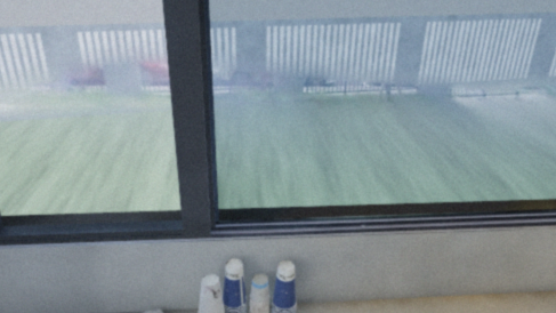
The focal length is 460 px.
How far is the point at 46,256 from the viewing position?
1.53 meters

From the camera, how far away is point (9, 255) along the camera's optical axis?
152.0 cm

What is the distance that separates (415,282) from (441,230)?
0.24 m

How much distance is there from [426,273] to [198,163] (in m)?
0.95

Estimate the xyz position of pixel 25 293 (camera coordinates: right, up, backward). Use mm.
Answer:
(-879, -476, -1593)

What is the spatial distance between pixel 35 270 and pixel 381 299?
1.25 m

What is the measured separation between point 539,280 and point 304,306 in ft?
3.02

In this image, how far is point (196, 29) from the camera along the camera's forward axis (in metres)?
1.27

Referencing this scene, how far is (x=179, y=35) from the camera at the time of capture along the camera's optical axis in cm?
127.1

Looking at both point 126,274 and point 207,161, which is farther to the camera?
point 126,274

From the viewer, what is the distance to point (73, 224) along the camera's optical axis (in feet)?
5.16

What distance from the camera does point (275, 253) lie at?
1615 millimetres

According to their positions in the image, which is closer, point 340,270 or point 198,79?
point 198,79

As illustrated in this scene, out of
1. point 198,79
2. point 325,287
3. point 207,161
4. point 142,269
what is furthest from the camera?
point 325,287

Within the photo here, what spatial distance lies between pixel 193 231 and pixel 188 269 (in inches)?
6.02

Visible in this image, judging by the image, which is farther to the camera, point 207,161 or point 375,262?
point 375,262

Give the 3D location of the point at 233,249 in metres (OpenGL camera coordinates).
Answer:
(-0.155, -0.323, -1.592)

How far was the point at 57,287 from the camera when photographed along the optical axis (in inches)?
62.78

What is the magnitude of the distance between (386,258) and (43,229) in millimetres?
1198

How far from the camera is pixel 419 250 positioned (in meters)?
1.67

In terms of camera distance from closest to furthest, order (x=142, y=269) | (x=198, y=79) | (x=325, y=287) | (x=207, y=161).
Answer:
1. (x=198, y=79)
2. (x=207, y=161)
3. (x=142, y=269)
4. (x=325, y=287)

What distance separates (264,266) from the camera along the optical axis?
1637mm

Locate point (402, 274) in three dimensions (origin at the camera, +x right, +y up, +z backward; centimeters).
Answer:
(46.2, -43.9, -171.1)
